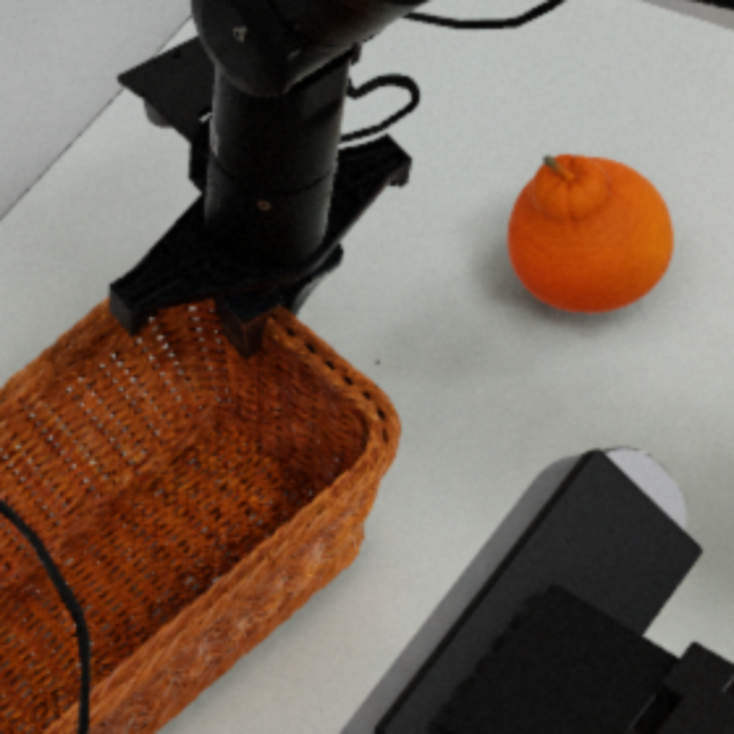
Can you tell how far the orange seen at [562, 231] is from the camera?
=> 103.8 cm.
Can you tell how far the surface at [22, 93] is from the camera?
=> 122.7 cm.
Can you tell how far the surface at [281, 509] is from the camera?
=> 103.4 cm.
